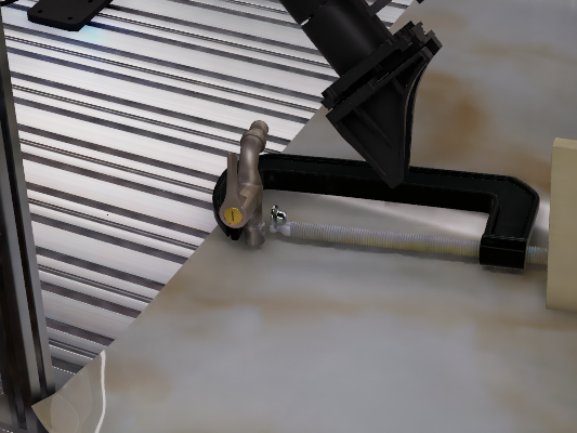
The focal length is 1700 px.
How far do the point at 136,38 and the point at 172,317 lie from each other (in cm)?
47.2

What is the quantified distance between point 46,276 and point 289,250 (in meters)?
0.217

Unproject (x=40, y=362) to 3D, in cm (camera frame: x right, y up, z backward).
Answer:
(-19.4, -11.4, -133.4)

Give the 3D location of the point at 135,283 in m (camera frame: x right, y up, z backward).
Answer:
(-0.135, -0.059, -1.510)

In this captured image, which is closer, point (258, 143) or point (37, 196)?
point (258, 143)

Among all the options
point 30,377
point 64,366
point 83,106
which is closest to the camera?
point 30,377

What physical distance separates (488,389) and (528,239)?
0.174 metres

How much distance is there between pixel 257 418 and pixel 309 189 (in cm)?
29.8

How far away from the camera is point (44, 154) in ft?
5.462

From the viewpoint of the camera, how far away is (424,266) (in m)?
1.487

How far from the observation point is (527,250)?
1.459 m

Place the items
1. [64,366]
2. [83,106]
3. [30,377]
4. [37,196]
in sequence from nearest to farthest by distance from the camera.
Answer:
1. [30,377]
2. [64,366]
3. [37,196]
4. [83,106]

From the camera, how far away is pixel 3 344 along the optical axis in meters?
1.309

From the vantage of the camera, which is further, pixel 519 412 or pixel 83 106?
pixel 83 106

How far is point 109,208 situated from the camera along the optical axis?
159.7 cm

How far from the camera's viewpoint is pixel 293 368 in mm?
1392

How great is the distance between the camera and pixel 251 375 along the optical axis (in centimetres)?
138.9

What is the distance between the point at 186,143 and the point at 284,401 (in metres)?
0.394

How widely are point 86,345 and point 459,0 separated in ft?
2.117

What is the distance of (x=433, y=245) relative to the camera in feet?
4.839

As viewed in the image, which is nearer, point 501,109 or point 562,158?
point 562,158

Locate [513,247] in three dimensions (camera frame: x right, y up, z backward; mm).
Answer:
(191, -26, -1451)

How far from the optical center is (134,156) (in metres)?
1.656
